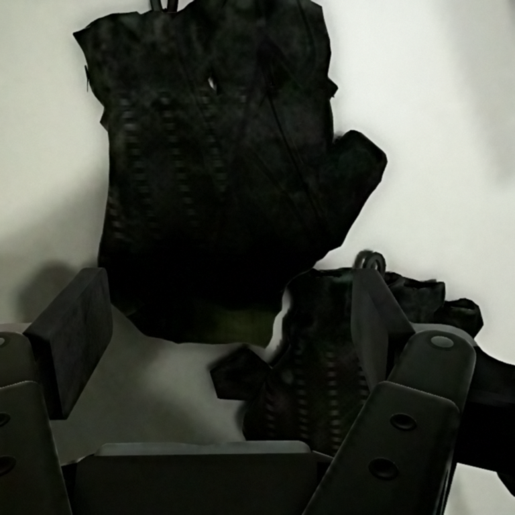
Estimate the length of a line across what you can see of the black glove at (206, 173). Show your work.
Real size ~ 12.2 cm
Edges: (108, 184), (386, 155)
Size in pixels = sqrt((386 - 108)**2 + (184 - 155)**2) = 280 px
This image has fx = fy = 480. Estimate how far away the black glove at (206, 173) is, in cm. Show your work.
Depth = focal length * real size / size in pixels = 480 * 12.2 / 280 = 20.9 cm
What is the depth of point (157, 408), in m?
0.285
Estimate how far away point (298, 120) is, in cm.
20.5
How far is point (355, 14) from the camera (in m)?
0.210
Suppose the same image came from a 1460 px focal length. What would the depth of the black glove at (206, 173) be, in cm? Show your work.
Depth = focal length * real size / size in pixels = 1460 * 12.2 / 280 = 63.6 cm
